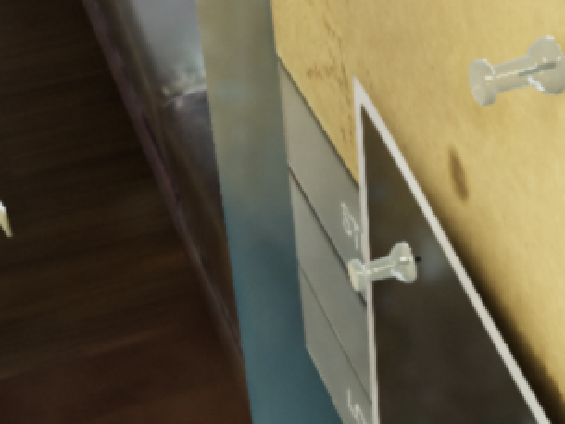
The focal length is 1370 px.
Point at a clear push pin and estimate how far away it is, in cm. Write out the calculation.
Location: (547, 54)
Edges: (468, 78), (564, 63)
Span in pixels = √((564 − 468)² + (78 − 63)²) = 97 px
True span ≈ 1.5 cm
Distance = focal length × true span / span in pixels = 1370 × 1.5 / 97 = 21.2 cm
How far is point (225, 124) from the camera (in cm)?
57.2
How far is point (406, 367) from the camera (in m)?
0.339
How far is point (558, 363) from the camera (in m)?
0.244
